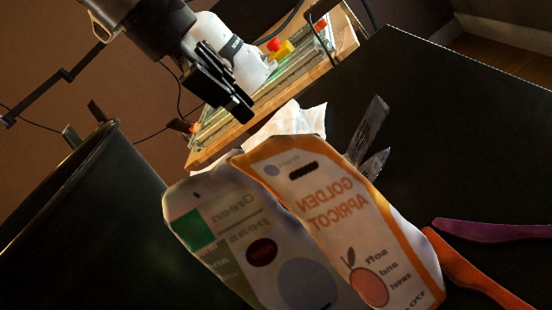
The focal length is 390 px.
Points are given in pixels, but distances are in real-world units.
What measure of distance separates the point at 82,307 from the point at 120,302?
35 millimetres

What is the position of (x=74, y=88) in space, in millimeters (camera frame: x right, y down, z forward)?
(-1044, -347, 1998)

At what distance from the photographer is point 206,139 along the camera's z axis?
3.745 ft

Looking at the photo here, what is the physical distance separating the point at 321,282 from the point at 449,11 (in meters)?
2.09

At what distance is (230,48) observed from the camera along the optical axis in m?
1.01

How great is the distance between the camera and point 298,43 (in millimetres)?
1184

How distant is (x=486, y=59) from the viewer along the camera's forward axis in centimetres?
181.6

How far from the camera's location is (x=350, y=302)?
365mm

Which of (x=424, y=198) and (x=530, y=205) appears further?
(x=424, y=198)

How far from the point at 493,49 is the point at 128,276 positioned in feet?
6.38

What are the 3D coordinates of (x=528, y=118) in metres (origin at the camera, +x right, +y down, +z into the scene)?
(0.259, -0.038, 0.410)

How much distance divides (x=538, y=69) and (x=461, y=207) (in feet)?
4.87

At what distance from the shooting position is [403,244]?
30.5 centimetres

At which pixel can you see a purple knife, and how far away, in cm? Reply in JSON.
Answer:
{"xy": [483, 232], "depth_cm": 34.9}

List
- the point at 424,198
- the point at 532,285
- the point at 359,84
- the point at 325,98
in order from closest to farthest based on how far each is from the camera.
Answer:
the point at 532,285 → the point at 424,198 → the point at 359,84 → the point at 325,98

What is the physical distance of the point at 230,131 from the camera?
1092 millimetres

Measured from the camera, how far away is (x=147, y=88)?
6.709ft

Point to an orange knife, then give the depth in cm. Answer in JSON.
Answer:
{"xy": [521, 309], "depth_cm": 28.7}

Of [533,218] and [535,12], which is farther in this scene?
[535,12]
